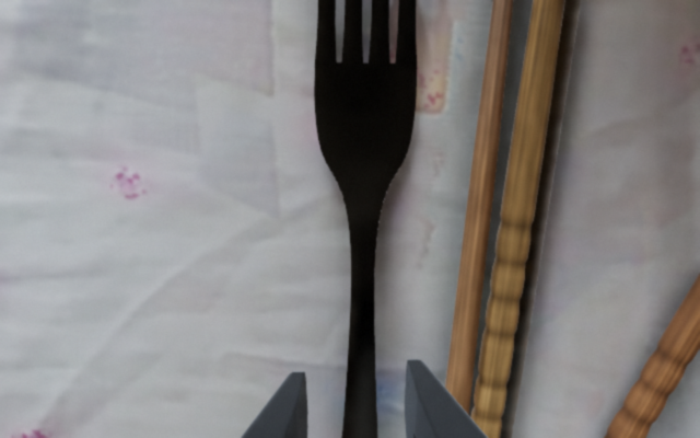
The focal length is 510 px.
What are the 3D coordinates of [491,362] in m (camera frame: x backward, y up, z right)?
(-0.125, -0.035, 0.035)

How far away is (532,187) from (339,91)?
4.9 centimetres

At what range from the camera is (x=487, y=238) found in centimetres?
12.2

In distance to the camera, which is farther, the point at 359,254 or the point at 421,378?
the point at 359,254

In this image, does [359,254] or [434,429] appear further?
[359,254]

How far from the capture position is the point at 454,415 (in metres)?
0.078

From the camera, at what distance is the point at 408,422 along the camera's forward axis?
10.2cm

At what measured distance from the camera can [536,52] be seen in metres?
0.110

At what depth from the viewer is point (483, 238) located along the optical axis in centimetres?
12.1

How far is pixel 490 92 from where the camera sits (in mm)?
114

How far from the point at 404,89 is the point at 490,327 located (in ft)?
0.199

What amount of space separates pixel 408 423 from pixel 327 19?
0.285ft

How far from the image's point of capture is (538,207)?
4.74 inches

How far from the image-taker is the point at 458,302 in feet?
0.412

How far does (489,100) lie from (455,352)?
6.1 centimetres

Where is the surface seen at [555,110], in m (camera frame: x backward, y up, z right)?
(-0.116, 0.025, 0.046)

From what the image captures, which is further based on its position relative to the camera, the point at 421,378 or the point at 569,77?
the point at 569,77
